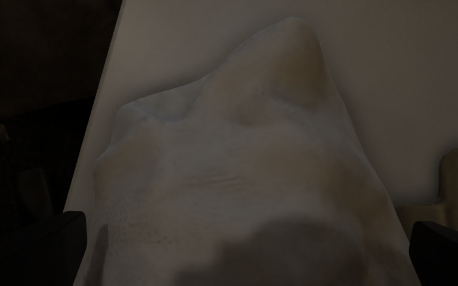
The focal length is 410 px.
Is the point at (173, 21) on the gripper's line, within 26 mm? (Y/N)
=> N
If I want the fingers aimed exactly at the point at (328, 40), how do I shift them without going forward?
=> right by 39 mm / up by 47 mm
Starting from the current fingertip position, how should the arm move in the gripper frame to reach the point at (296, 90)?
=> right by 17 mm / up by 33 mm / forward by 35 mm
how far in front of the tool tip is the point at (173, 21), along the approach
=> approximately 87 mm
